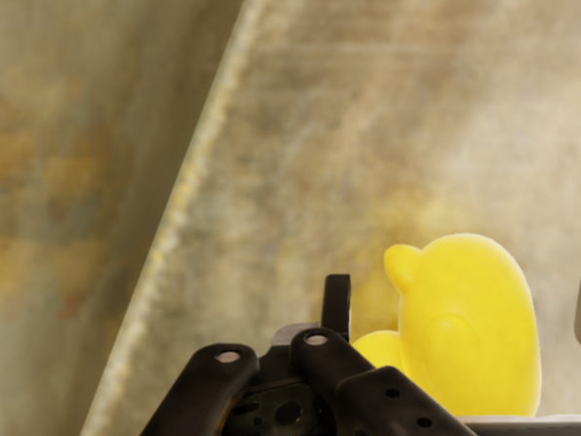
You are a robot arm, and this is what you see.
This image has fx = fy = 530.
The camera depth at the point at (267, 59) is 19 cm.
Between the point at (246, 350) and the point at (500, 95), the lens is nearest to the point at (246, 350).
The vector from the point at (516, 115) to the point at (556, 14) has a length of 4 cm.
Along the camera's viewing axis, the point at (516, 115) is 18 cm out.
Measured from the camera, the point at (7, 416) is 14 cm away.
